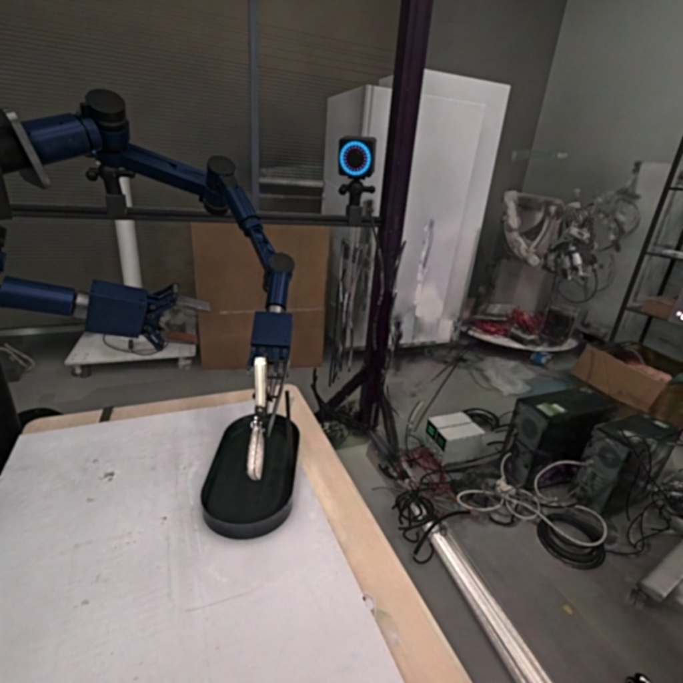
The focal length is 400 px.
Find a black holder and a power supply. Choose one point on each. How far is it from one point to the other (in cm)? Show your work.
Black holder: at (231, 486), depth ≈ 70.6 cm
Power supply: at (451, 444), depth ≈ 169.0 cm
Gap in the image plane ≈ 68.1 cm
Depth gap = 169.0 - 70.6 = 98.4 cm
Straight-line distance = √(gap in the image plane² + depth gap²) = √(68.1² + 98.4²) = 119.7 cm
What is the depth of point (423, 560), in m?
1.32
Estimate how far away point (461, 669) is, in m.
0.49
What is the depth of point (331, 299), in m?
2.56
